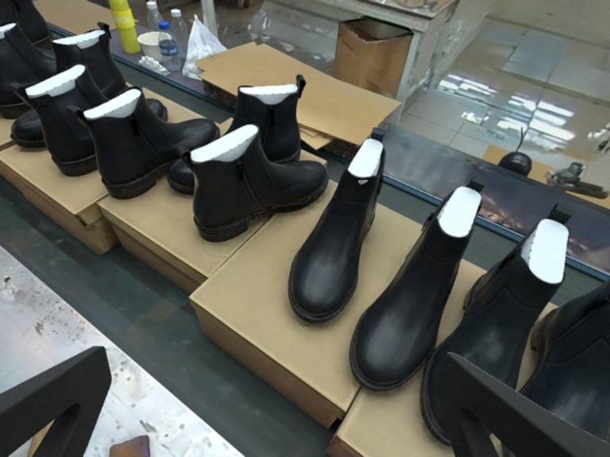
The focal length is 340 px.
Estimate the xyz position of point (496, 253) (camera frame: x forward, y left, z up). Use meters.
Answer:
(0.733, -0.409, -0.053)

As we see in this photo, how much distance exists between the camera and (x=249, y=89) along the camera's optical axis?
55.4cm

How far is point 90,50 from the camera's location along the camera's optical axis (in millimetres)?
667

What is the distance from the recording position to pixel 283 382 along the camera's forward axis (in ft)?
1.572

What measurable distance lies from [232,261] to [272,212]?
0.111m

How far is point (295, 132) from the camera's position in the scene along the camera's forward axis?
62.2 centimetres

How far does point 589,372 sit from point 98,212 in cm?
72.3

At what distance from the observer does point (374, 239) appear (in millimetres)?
570

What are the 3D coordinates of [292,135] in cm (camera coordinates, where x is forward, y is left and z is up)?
(62.0, 2.2, 16.8)

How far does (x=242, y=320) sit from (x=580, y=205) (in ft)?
2.817

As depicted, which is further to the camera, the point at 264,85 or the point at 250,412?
the point at 264,85

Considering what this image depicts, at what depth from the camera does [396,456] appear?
37.1cm

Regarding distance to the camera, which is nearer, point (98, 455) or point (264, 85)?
point (98, 455)

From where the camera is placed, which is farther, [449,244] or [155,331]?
[155,331]

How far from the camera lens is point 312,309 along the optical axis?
438mm

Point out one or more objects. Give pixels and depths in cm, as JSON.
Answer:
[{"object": "black leather boot", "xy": [222, 201], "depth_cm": 49.5}]

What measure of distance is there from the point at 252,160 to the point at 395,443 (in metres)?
0.389

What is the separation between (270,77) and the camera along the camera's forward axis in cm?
100.5
